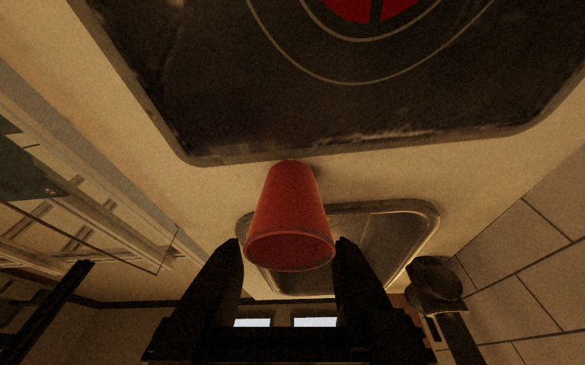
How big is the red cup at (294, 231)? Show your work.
Physical size ≈ 5.7 cm
Opposite edges: (282, 271), (313, 174)
Size in pixels = √((313 - 282)² + (271 - 174)²) = 102 px
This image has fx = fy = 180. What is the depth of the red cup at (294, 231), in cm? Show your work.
Depth = focal length × physical size / size in pixels = 180 × 5.7 / 102 = 10.1 cm
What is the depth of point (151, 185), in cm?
12.8
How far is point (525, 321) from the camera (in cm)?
14.0
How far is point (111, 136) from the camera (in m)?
0.10
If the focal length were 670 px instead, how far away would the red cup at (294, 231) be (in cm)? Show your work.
Depth = focal length × physical size / size in pixels = 670 × 5.7 / 102 = 37.4 cm
